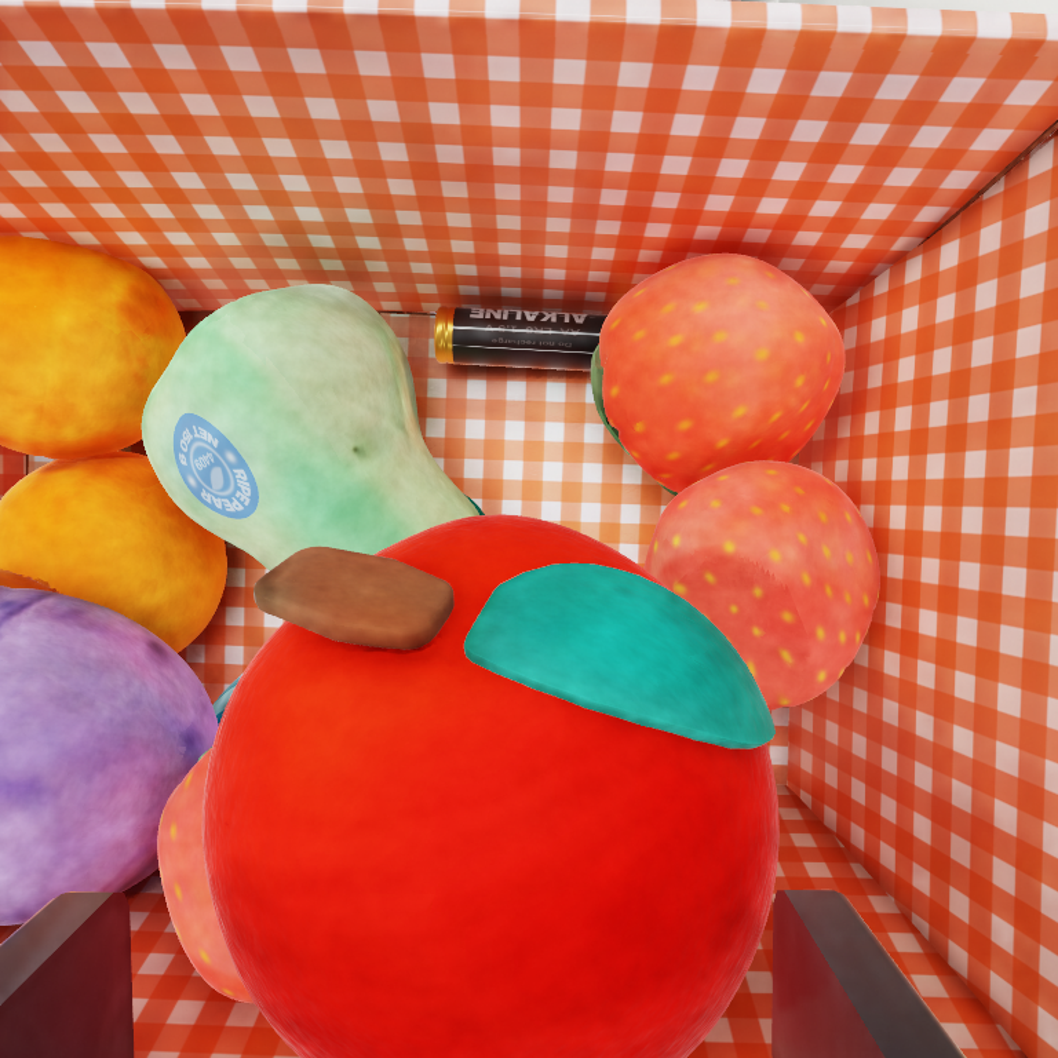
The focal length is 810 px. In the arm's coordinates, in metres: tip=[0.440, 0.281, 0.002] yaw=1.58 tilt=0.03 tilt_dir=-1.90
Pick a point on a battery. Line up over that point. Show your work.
Battery: at (491, 336)
Going straight down, the gripper lands at: (500, 740)
Gap right in the image ≈ -0.005 m
Gap up in the image ≈ 0.089 m
Image right, in the arm's axes = (cos(yaw), sin(yaw)) = (cos(1.58), sin(1.58)) = (-0.009, 1.000)
Image up, in the arm's axes = (-sin(yaw), cos(yaw)) = (-1.000, -0.009)
Move = gap right · image right + gap up · image up = -0.005 · (-0.009, 1.000) + 0.089 · (-1.000, -0.009) = (-0.089, -0.006) m
Goal = tip + move = (0.440, 0.281) + (-0.089, -0.006) = (0.351, 0.275) m
Length of the move = √((-0.089)² + (-0.006)²) = 0.089 m
Lined up to begin with (within 0.02 m)? 0.089 ≥ 0.02, so no
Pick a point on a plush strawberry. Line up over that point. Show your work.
Plush strawberry: at (706, 371)
Going straight down, the gripper lands at: (500, 740)
Gap right in the image ≈ 0.041 m
Gap up in the image ≈ 0.075 m
Image right, in the arm's axes = (cos(yaw), sin(yaw)) = (cos(1.58), sin(1.58)) = (-0.009, 1.000)
Image up, in the arm's axes = (-sin(yaw), cos(yaw)) = (-1.000, -0.009)
Move = gap right · image right + gap up · image up = 0.041 · (-0.009, 1.000) + 0.075 · (-1.000, -0.009) = (-0.075, 0.040) m
Goal = tip + move = (0.440, 0.281) + (-0.075, 0.040) = (0.365, 0.321) m
Length of the move = √((-0.075)² + 0.040²) = 0.085 m
Lined up to begin with (within 0.02 m)? 0.085 ≥ 0.02, so no
